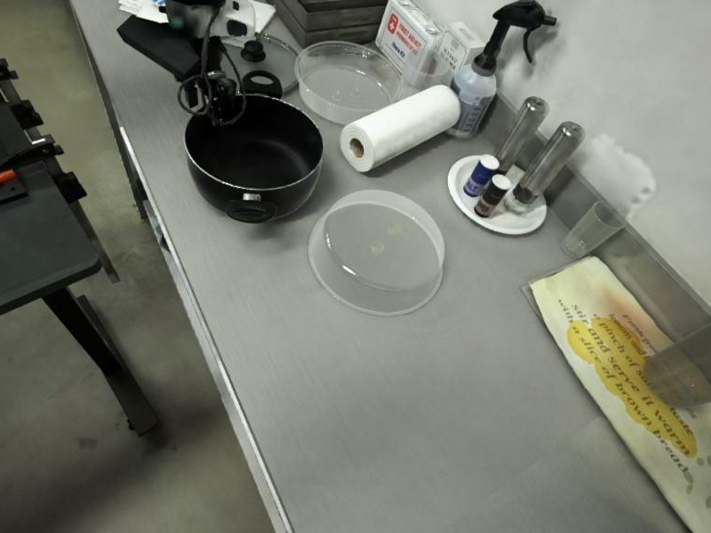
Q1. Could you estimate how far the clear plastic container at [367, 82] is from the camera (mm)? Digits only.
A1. 1102

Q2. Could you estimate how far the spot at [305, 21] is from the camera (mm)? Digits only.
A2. 1076

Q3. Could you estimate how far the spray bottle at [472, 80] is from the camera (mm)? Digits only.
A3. 953

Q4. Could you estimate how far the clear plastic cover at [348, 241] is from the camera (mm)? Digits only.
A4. 744

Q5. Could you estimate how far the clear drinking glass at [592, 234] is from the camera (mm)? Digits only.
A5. 855

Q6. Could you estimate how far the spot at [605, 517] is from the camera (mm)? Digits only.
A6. 647

